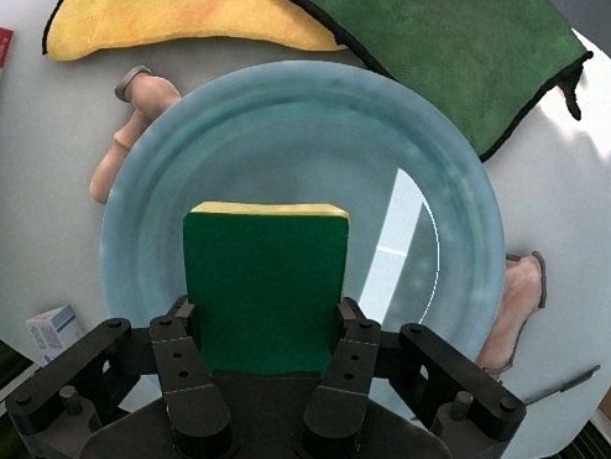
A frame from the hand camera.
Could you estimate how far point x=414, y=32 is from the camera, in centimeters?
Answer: 21.3 centimeters.
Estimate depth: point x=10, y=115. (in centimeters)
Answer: Close to 23.7 centimeters.
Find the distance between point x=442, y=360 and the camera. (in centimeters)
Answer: The camera is 8.6 centimeters from point x=442, y=360.
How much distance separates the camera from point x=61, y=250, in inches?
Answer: 10.6 inches from the camera.
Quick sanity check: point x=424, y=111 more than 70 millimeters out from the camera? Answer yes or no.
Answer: yes
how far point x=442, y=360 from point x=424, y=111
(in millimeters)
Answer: ~119 millimeters
